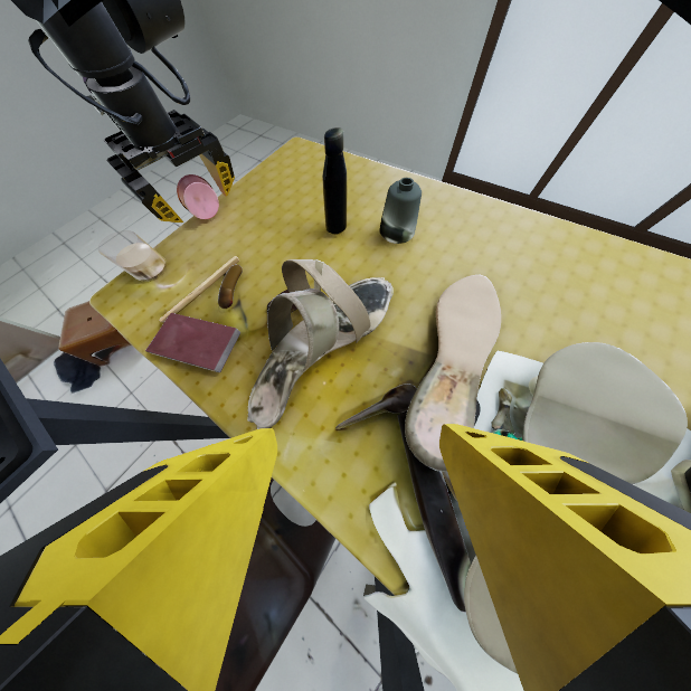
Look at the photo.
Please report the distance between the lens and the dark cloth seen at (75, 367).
From the lens, the dark cloth seen at (75, 367) is about 1122 millimetres away.
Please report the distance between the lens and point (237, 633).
From the lens, point (237, 633) is about 380 millimetres away.
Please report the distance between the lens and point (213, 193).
From the lens, point (213, 193) is about 348 millimetres away.
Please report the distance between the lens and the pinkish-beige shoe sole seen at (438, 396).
From the lens, the pinkish-beige shoe sole seen at (438, 396) is about 185 millimetres away.
